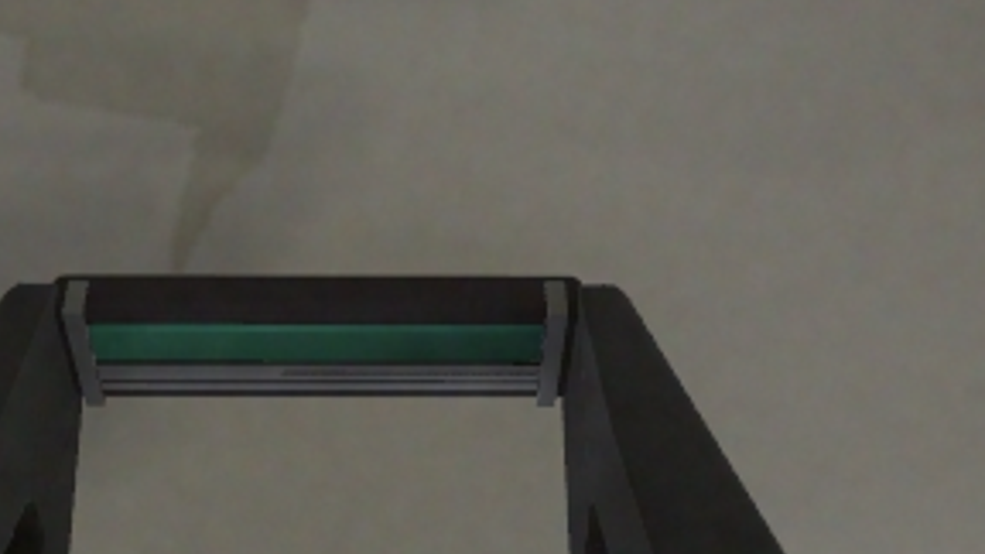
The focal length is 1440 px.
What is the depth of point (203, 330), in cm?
10.4
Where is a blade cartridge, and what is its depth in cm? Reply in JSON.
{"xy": [97, 340], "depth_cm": 10.5}
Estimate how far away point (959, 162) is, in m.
0.14
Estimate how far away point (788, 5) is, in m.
0.13
